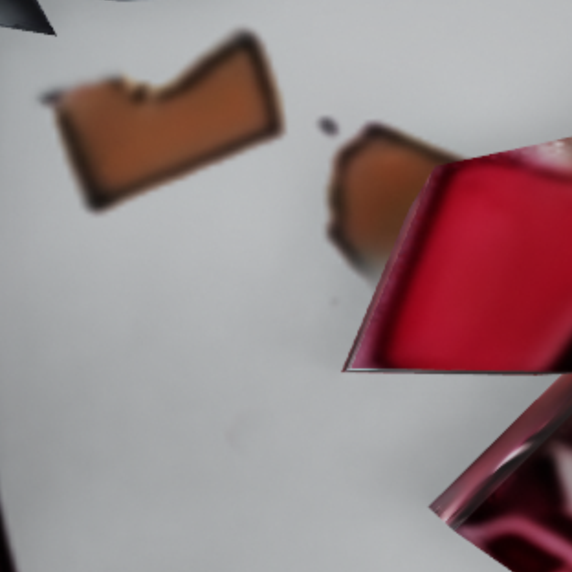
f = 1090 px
Between the surface at x=521, y=554 and the surface at x=444, y=501, the one lying at greater depth is the surface at x=444, y=501.
From where the picture was taken, the surface at x=451, y=360 is about 20.9 cm away.
From the surface at x=521, y=554 to the surface at x=360, y=362 it is 5.0 cm.
The direct distance between the surface at x=560, y=528 and the surface at x=444, y=501 works out to 3.8 cm.
Measured in 3D, the distance from the surface at x=451, y=360 to the surface at x=446, y=235 is 2.4 cm.
From where the picture was taken, the surface at x=360, y=362 is about 20.9 cm away.
